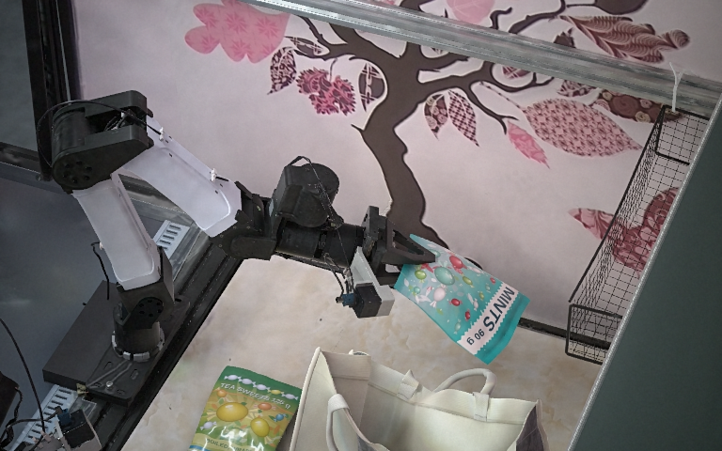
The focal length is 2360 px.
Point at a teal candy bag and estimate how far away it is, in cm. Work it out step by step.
Location: (494, 318)
Edge pixels: (403, 266), (513, 334)
Size in pixels = √((513 − 403)² + (334 − 266)²) = 129 px
Real size ≈ 16.7 cm
Distance from the camera = focal length × real size ÷ size in pixels = 2360 × 16.7 ÷ 129 = 305.5 cm
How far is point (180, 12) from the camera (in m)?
3.19
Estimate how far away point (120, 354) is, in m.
3.15
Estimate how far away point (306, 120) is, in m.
3.24
